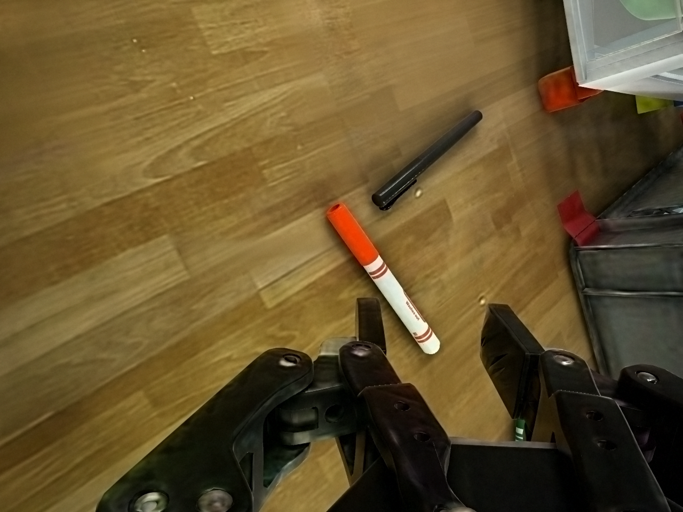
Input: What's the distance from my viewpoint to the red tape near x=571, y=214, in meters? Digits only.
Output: 0.483
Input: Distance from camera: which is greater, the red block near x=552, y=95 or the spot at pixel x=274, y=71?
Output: red block near x=552, y=95
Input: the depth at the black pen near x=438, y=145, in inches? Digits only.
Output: 14.2
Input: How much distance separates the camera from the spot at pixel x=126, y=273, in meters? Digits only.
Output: 0.244
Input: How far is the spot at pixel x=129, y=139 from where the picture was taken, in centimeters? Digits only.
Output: 24.5
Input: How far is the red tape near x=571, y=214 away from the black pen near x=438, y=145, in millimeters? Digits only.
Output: 208
